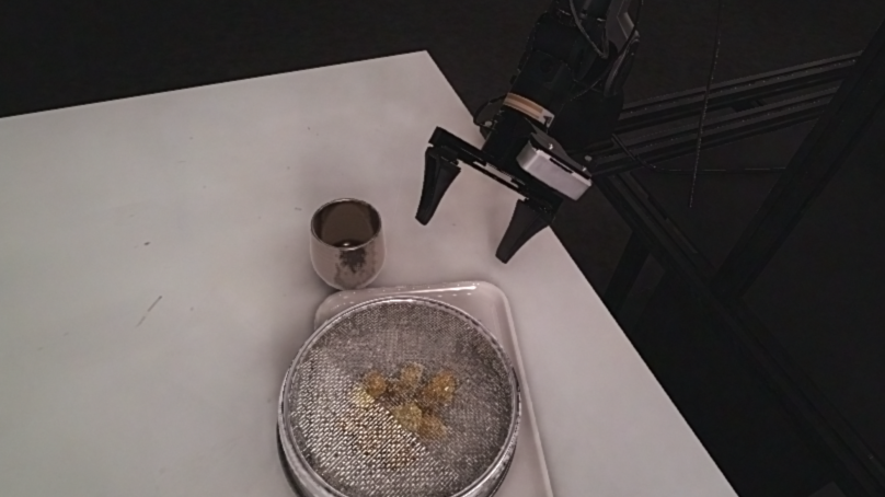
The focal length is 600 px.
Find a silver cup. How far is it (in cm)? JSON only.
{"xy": [347, 226], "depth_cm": 62.9}
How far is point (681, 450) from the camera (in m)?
0.549
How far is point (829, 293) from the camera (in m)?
0.728
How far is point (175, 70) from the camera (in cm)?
200.2
